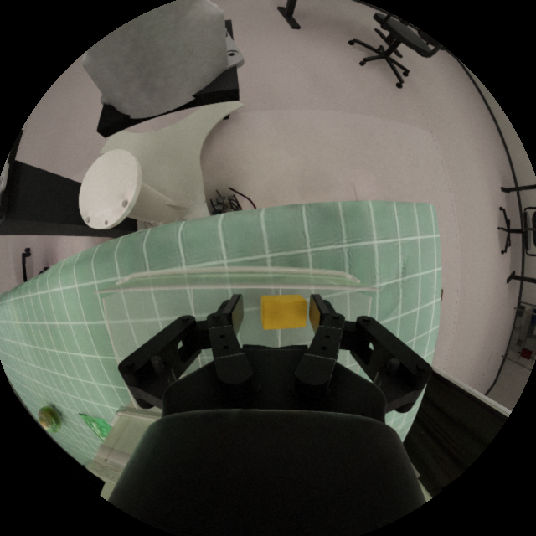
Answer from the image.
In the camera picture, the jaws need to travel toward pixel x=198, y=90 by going up.
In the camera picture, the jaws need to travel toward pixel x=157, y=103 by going up.
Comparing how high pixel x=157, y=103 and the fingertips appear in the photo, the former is higher.
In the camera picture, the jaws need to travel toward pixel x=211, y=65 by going up.
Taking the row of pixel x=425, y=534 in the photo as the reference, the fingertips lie above it.
